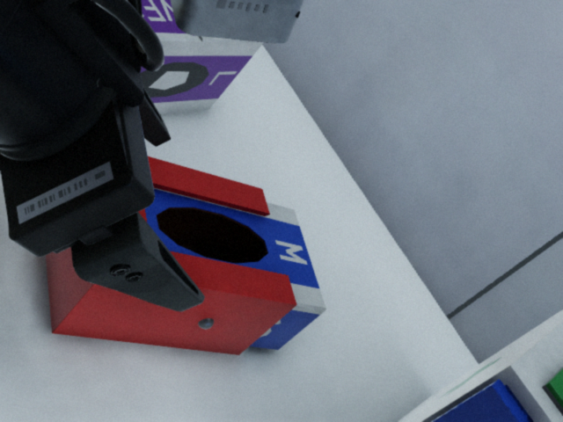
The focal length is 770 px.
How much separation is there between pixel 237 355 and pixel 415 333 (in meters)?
0.16

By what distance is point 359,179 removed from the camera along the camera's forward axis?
606 mm

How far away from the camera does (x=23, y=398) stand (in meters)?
0.32

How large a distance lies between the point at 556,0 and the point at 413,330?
0.24 m

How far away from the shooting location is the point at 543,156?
0.51 metres

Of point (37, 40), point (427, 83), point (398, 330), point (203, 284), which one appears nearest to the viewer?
point (37, 40)

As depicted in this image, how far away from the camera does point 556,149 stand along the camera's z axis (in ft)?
1.66

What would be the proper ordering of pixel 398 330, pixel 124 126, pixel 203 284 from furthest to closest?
pixel 398 330 → pixel 203 284 → pixel 124 126

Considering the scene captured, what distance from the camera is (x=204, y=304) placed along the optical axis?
359 millimetres

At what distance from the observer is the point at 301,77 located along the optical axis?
2.076 feet

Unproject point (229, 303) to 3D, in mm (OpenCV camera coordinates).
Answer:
(-25, 44, 364)

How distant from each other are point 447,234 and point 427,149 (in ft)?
0.21

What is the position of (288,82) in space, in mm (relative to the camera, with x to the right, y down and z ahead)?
(5, -107, 637)

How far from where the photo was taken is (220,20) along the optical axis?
0.829ft

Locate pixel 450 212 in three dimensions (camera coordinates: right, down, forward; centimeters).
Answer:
(12.3, 0.1, 55.9)

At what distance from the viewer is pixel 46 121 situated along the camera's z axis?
259 mm

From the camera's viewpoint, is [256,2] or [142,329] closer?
[256,2]

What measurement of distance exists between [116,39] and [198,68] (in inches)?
8.21

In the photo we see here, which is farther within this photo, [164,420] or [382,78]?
[382,78]

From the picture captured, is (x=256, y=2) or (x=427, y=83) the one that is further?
(x=427, y=83)

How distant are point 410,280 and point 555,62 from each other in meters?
0.18

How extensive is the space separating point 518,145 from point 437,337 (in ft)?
0.47

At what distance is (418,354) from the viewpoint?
513 mm
